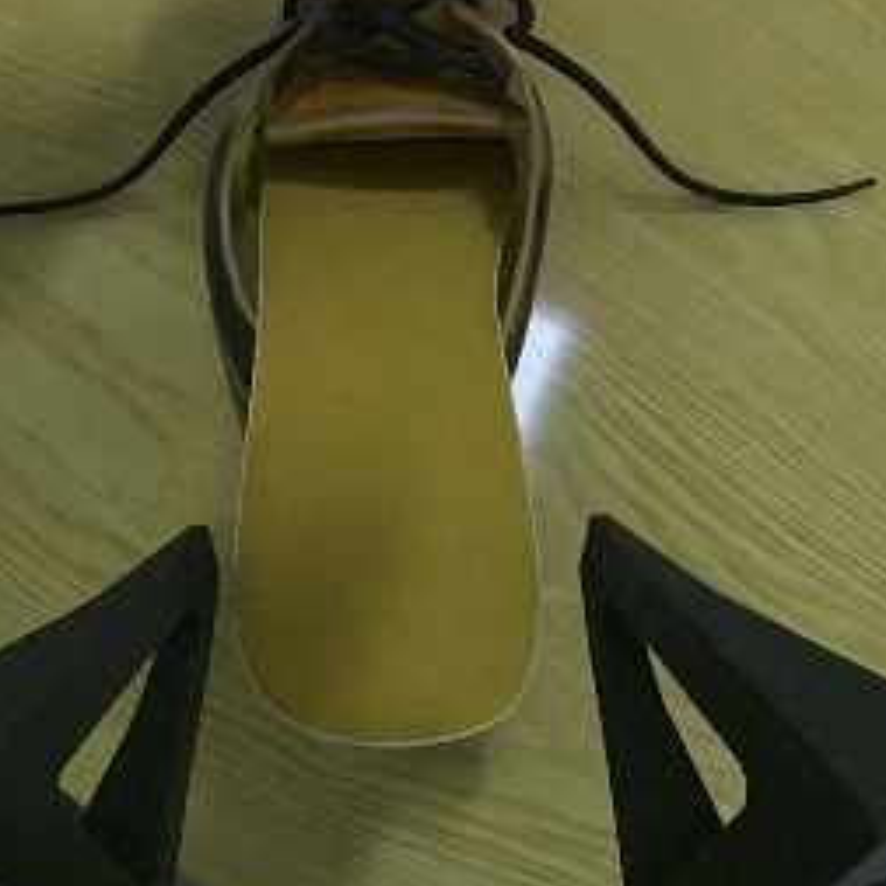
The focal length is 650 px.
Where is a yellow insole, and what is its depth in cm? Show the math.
Position in the image: (411, 393)
Opposite edges: (246, 441), (520, 441)
Span in the image = 520 - 246 = 274 px
True span: about 5.2 cm
Depth = focal length * true span / span in the image = 650 * 5.2 / 274 = 12.3 cm
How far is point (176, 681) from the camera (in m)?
0.09
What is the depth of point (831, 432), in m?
0.21
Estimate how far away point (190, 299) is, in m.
0.23
